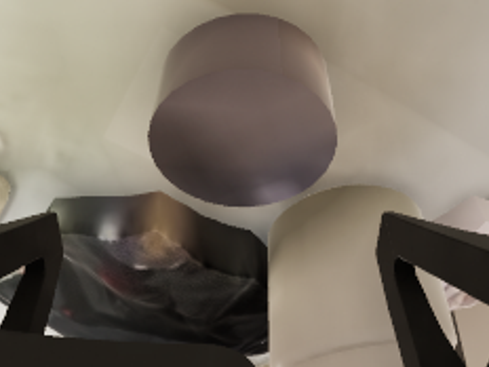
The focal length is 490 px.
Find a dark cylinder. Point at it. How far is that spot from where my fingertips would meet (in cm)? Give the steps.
Where the fingertips would meet: pixel (219, 236), depth ≈ 12.9 cm
Dark cylinder: pixel (218, 110), depth ≈ 13.1 cm
Ahead = object depth - fingertip depth = 13.1 - 12.9 = 0.2 cm
Right of the fingertips ≈ 0.0 cm
Down from the fingertips ≈ -3.4 cm
Straight-line distance = √(ahead² + right² + down²) = √(0.2² + 0.0² + (-3.4)²) = 3.4 cm
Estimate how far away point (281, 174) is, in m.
0.144
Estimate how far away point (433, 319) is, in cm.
10.3
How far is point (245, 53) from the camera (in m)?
0.126
